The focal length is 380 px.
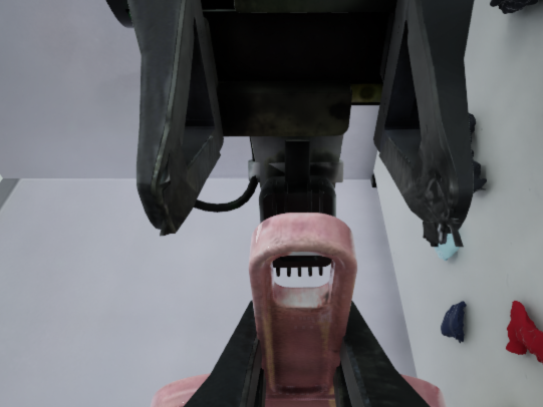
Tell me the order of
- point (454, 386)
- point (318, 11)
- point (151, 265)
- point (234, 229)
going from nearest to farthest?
point (318, 11) → point (454, 386) → point (151, 265) → point (234, 229)

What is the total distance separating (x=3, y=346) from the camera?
709 mm

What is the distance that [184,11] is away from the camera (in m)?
0.093

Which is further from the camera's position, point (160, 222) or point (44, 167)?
point (44, 167)

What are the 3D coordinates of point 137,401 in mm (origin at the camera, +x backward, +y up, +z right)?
(-630, -321, -216)

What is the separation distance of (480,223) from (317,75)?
0.314 meters

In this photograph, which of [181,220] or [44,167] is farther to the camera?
[44,167]

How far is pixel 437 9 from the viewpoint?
90 millimetres

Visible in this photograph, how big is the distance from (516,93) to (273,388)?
0.324m

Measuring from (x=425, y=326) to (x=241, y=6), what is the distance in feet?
1.784

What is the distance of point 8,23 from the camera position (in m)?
0.735

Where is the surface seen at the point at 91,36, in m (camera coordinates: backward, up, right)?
(-0.743, 0.321, -0.343)

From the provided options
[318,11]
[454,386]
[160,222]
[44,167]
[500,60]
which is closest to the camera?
[160,222]

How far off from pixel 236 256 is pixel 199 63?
719 millimetres

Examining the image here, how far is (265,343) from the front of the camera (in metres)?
0.093

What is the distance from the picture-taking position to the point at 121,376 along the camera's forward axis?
2.161 ft

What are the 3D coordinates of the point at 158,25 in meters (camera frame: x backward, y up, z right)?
(-0.092, 0.043, -0.027)

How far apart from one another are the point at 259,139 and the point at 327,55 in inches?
2.50

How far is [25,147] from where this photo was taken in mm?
948

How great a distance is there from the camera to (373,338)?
3.48 inches

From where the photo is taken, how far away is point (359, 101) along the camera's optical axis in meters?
0.158

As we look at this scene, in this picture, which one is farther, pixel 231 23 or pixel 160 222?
pixel 231 23

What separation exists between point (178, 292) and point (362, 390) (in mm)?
735
